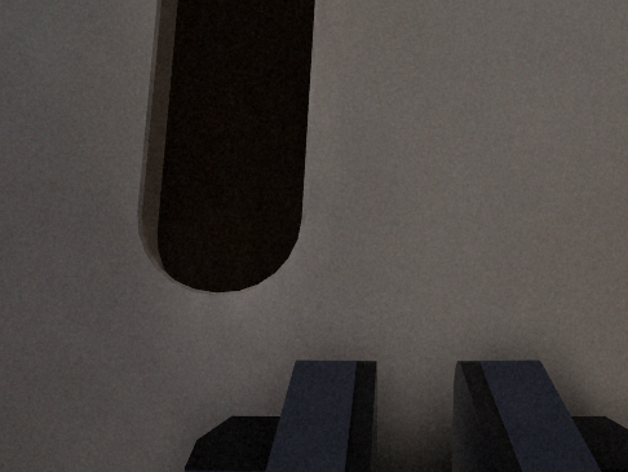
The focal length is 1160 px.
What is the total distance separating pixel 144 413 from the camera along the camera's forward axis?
11.5cm

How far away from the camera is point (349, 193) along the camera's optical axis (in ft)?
0.39

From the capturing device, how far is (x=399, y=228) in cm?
11.8

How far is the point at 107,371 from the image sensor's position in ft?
0.38

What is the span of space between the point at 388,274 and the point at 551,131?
0.075 ft

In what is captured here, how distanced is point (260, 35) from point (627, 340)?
0.14 m

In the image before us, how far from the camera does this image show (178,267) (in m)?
0.22

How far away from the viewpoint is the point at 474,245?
11.7cm

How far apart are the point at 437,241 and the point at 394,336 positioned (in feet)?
0.04

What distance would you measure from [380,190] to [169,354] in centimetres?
2.7

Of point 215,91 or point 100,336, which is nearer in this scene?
point 100,336

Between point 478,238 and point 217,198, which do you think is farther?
point 217,198

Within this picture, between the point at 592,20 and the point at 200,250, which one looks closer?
the point at 592,20

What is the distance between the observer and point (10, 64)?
12.4 centimetres

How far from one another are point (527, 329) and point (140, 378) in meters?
0.04

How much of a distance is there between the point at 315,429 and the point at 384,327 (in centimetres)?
3.7

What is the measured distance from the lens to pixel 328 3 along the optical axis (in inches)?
4.88

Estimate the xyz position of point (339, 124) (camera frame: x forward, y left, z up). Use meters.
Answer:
(0.121, -0.003, 0.012)

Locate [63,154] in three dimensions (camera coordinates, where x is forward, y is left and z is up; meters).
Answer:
(0.121, 0.026, 0.008)

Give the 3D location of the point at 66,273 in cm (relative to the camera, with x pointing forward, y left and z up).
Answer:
(11.9, 2.5, -0.4)

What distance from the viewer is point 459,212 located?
0.12 m
